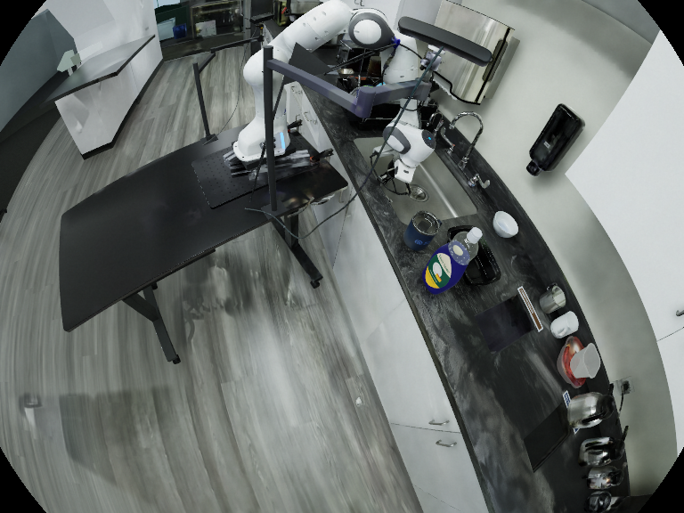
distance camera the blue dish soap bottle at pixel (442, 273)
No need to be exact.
about 70 cm
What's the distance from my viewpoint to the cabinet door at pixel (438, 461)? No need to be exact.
about 75 cm
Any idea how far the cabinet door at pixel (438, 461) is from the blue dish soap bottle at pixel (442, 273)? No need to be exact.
about 72 cm
